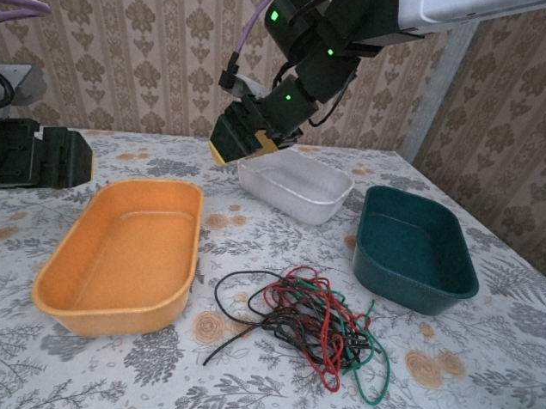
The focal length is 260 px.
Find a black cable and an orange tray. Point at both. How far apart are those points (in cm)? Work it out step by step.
Black cable: pixel (260, 271), depth ≈ 35.3 cm
Orange tray: pixel (132, 253), depth ≈ 39.4 cm
Gap across the image ≈ 19.7 cm
Depth gap = 39.4 − 35.3 = 4.1 cm
Distance = √(gap across the image² + depth gap²) = √(19.7² + 4.1²) = 20.1 cm
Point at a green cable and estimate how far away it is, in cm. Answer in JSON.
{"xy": [365, 362], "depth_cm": 27.9}
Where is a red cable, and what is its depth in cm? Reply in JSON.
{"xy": [331, 365], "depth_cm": 25.6}
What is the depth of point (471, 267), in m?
0.37
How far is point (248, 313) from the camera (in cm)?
34.0
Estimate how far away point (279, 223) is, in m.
0.50
